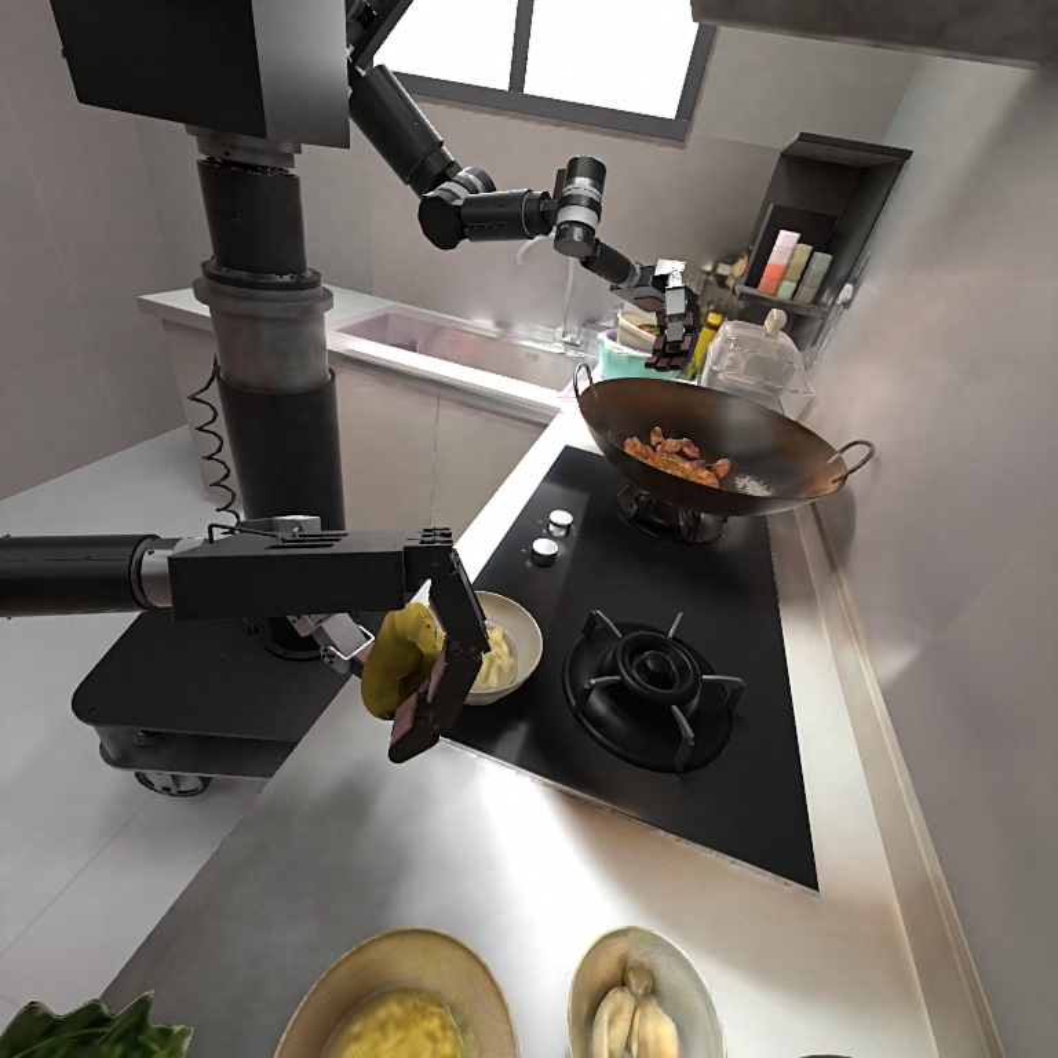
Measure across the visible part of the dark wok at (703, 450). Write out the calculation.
True span: about 43.1 cm
Opposite edges: (581, 415), (838, 489)
Span in pixels = sqrt((838 - 581)^2 + (489 - 415)^2) = 267 px
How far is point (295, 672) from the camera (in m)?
0.995
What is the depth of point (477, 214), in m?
0.893
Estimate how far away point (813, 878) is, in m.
0.462
